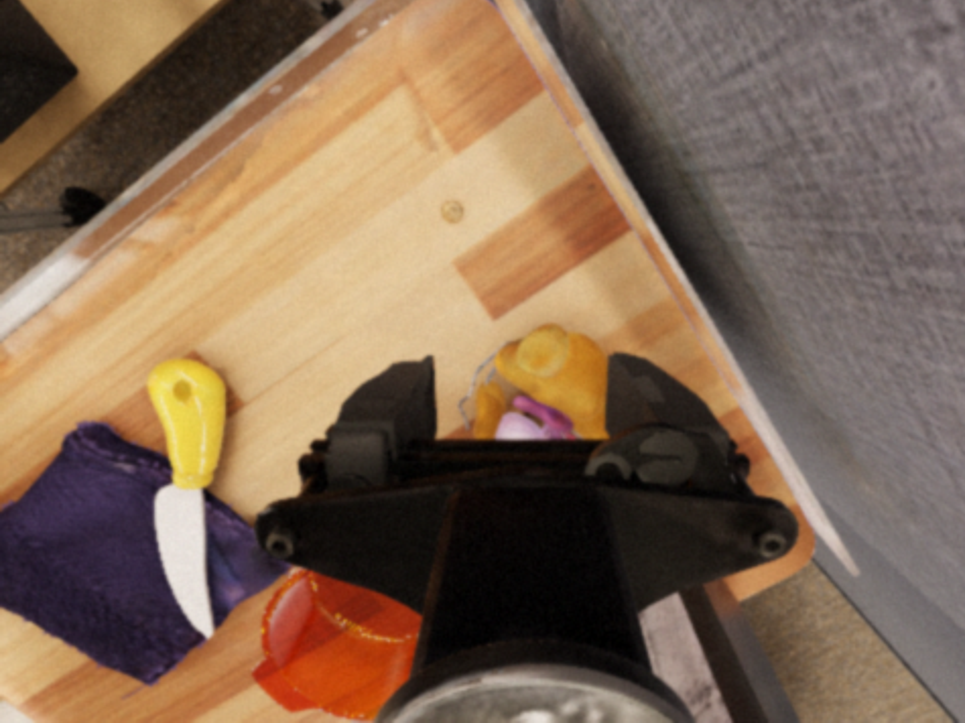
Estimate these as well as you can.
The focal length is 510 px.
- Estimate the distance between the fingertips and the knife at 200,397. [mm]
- approximately 133mm
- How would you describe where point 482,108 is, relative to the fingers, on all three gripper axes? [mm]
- 14mm left, 86mm up and 54mm forward
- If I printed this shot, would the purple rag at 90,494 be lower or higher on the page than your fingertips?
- lower
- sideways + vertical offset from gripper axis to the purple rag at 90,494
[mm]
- 184mm left and 67mm down
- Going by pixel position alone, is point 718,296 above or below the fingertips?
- above
